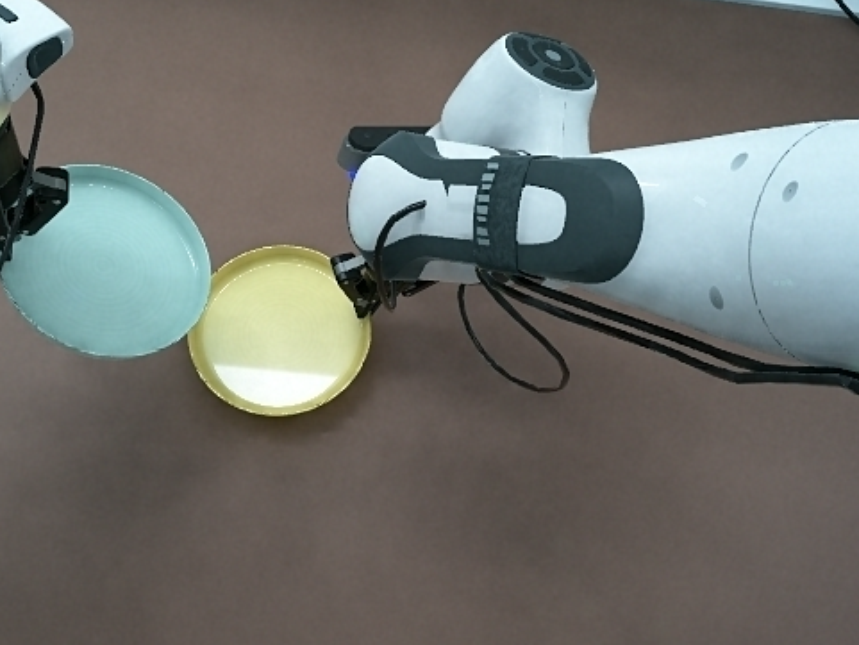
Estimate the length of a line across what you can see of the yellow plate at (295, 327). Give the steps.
Actual size: about 17.9 cm
Edge pixels: (226, 264), (325, 401)
Apparent size = sqrt((325 - 226)^2 + (401 - 264)^2) = 169 px
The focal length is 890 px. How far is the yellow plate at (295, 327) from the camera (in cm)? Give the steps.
Depth = focal length * actual size / apparent size = 890 * 17.9 / 169 = 94.3 cm
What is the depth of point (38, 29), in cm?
54.9
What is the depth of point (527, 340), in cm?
91.9
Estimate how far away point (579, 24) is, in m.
1.12
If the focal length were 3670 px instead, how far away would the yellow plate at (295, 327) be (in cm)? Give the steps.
Depth = focal length * actual size / apparent size = 3670 * 17.9 / 169 = 388.7 cm
